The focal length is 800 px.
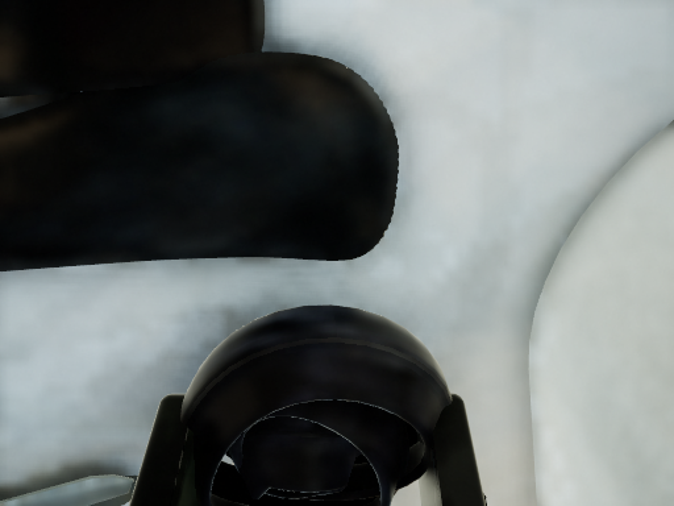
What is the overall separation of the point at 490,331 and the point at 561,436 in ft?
0.084

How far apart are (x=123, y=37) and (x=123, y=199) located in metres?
0.025

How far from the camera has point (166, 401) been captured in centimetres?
13.5

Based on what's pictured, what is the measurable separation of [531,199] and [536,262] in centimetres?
1.5

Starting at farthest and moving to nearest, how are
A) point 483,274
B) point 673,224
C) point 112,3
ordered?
point 483,274
point 673,224
point 112,3

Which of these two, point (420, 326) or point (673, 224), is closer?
point (673, 224)

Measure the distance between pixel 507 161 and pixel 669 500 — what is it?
0.201ft

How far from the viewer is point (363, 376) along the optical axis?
12.2 centimetres

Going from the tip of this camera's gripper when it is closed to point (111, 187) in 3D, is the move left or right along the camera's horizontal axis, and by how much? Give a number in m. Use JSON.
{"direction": "left", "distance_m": 0.030}

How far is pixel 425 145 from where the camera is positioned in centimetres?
13.7

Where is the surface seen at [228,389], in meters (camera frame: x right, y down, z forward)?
(-0.017, 0.021, 0.125)

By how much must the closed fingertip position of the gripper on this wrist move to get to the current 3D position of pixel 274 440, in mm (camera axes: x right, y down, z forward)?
(-6, -1, -16)

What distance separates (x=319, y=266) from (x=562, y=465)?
69 millimetres

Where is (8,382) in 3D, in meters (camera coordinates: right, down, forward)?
(-0.060, 0.024, 0.147)

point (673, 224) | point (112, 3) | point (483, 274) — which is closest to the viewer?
point (112, 3)

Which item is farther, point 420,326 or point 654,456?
point 420,326

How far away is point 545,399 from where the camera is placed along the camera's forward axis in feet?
0.546

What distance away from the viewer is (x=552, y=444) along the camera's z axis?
171 mm

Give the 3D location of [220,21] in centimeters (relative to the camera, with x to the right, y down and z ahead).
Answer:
(-1.7, -3.3, 11.4)

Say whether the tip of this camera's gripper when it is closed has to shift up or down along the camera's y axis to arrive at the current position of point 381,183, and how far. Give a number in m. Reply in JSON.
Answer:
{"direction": "up", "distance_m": 0.042}

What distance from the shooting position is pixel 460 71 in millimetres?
131

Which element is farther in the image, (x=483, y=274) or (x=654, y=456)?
(x=483, y=274)

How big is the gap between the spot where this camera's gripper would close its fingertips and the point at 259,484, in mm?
20

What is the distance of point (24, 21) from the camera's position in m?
0.107

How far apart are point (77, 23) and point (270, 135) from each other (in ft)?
0.104

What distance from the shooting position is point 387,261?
149mm

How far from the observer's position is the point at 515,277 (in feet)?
0.518
